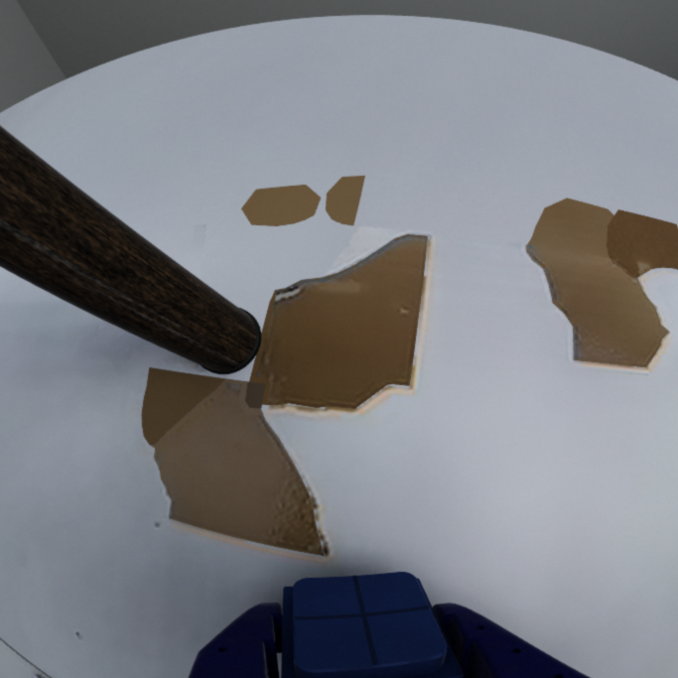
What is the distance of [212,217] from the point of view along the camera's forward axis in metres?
0.14

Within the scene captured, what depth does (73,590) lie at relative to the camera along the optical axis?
0.317ft

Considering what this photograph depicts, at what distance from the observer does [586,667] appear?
7.1 centimetres

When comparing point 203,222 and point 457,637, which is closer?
point 457,637

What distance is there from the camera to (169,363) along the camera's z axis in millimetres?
123

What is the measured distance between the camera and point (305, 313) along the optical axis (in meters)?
0.12

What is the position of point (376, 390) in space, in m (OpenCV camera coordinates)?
(0.011, 0.015, 0.112)

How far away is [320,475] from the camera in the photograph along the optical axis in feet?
0.35

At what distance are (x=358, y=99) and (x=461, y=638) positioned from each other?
206 millimetres

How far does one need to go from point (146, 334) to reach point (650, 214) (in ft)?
0.65

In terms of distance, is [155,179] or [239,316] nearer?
[239,316]

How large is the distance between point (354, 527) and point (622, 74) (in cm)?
31.2

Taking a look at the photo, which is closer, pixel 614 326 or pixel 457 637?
pixel 457 637

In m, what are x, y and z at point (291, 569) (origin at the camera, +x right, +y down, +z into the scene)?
(-0.014, 0.067, 0.096)

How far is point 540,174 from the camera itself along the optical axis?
13.6 centimetres

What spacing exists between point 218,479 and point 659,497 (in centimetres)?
14.6

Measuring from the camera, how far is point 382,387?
0.369 ft

